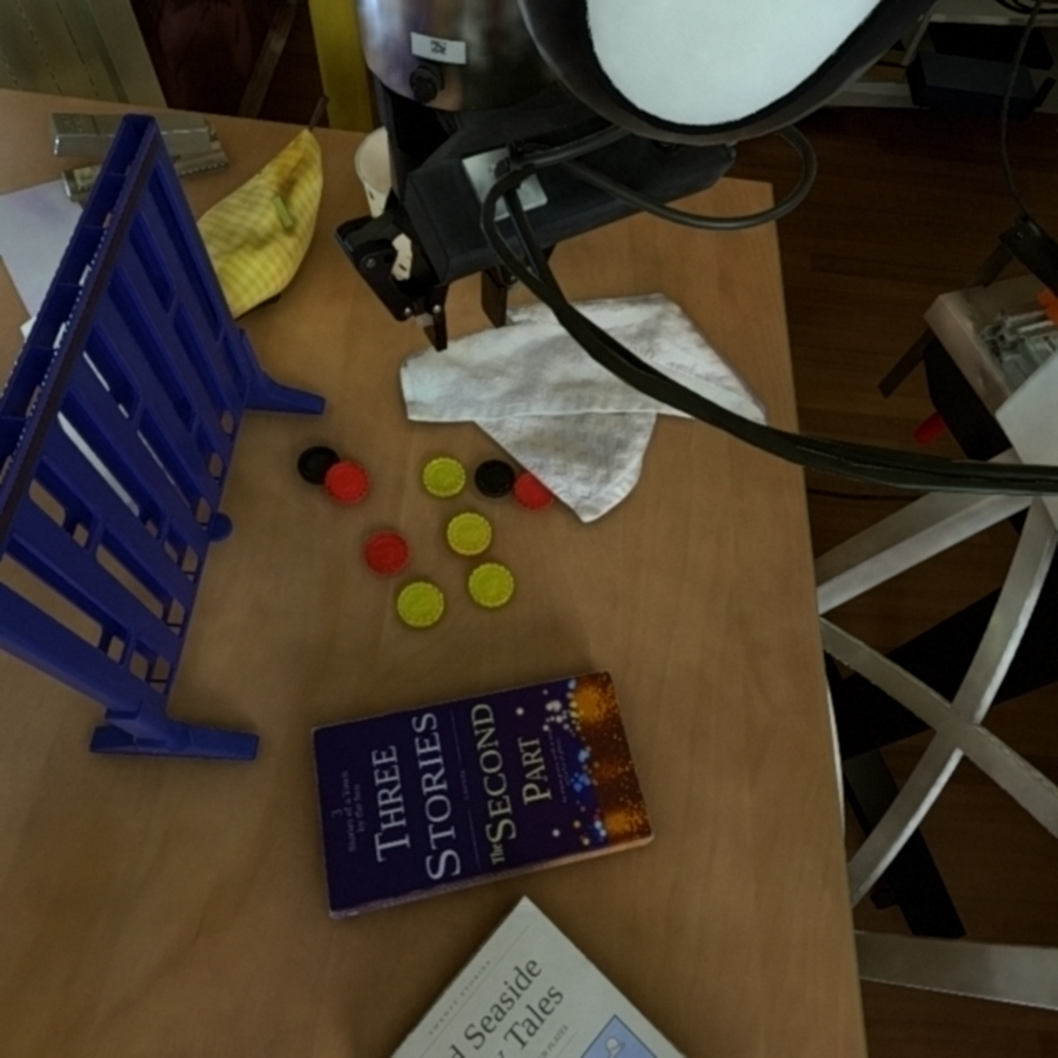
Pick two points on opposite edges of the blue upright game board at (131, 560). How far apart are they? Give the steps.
True size ≈ 32.4 cm
Opposite edges: (93, 753), (197, 226)
Apparent size = √((197 − 93)² + (753 − 226)²) = 537 px
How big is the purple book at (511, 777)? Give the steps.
True size ≈ 19.0 cm
Opposite edges: (321, 824), (630, 749)
Apparent size = √((630 − 321)² + (824 − 749)²) = 318 px
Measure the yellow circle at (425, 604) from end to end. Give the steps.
True size ≈ 3.1 cm
Opposite edges: (398, 604), (443, 604)
Apparent size = 443 − 398 = 45 px
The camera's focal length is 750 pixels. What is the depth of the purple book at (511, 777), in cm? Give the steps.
Distance = focal length × true size / apparent size = 750 × 19.0 / 318 = 44.8 cm
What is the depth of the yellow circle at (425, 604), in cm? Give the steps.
Distance = focal length × true size / apparent size = 750 × 3.1 / 45 = 51.7 cm
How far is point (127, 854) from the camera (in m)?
0.443
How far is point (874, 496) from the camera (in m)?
1.340
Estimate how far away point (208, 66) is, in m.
1.600
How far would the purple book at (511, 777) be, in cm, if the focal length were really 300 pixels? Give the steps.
Distance = focal length × true size / apparent size = 300 × 19.0 / 318 = 17.9 cm
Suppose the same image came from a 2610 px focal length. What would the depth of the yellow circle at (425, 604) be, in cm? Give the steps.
Distance = focal length × true size / apparent size = 2610 × 3.1 / 45 = 179.8 cm
